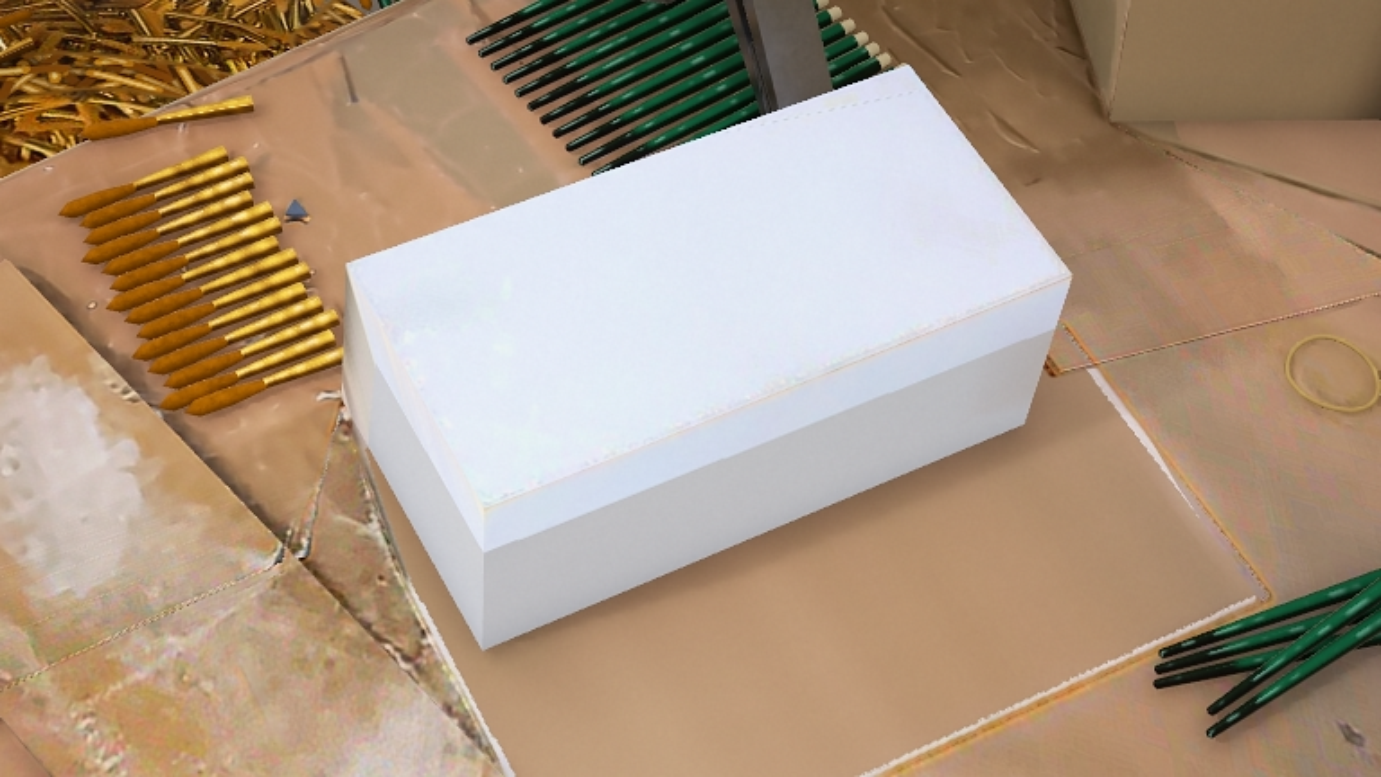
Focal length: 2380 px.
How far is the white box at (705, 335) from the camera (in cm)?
80.0
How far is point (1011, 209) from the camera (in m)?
0.806
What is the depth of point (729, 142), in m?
0.815
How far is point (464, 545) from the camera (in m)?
0.756
